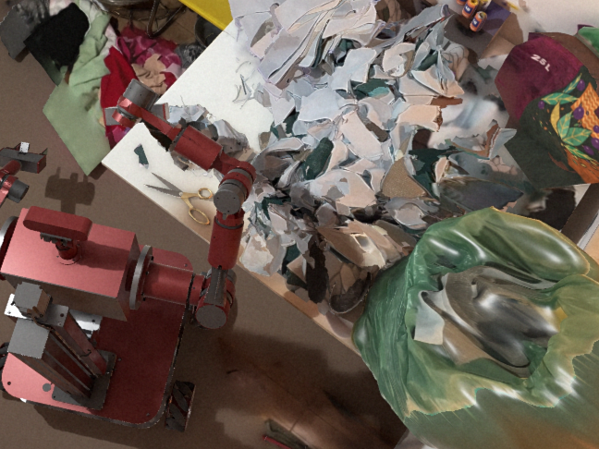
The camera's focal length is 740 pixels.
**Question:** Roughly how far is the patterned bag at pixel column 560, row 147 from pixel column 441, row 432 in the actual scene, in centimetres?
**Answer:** 99 centimeters

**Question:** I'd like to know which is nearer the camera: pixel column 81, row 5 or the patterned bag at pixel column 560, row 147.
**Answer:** the patterned bag at pixel column 560, row 147

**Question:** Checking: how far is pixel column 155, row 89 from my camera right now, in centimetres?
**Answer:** 316 centimeters

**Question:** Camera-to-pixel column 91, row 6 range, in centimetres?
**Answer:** 323 centimeters

